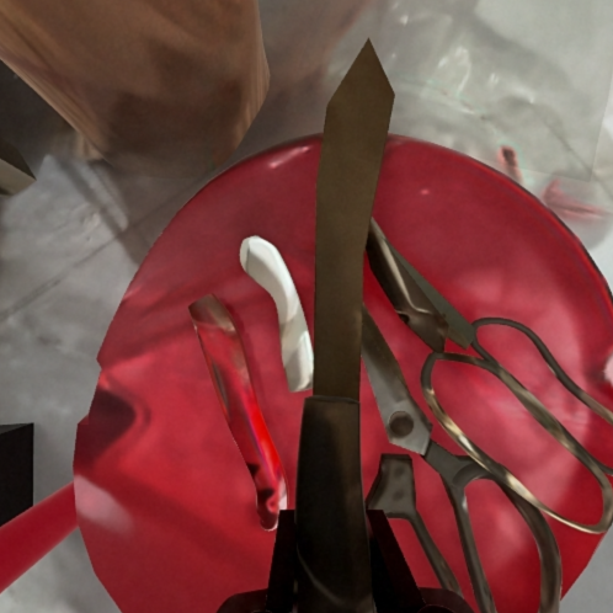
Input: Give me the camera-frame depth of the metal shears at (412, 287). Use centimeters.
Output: 15.8 cm
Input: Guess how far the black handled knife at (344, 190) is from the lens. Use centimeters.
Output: 11.0 cm
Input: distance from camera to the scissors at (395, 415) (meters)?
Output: 0.156 m
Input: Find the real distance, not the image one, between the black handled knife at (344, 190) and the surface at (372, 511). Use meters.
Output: 0.122 m
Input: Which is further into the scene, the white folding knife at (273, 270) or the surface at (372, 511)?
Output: The white folding knife at (273, 270)
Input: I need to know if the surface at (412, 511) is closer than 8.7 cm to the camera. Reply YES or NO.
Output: NO
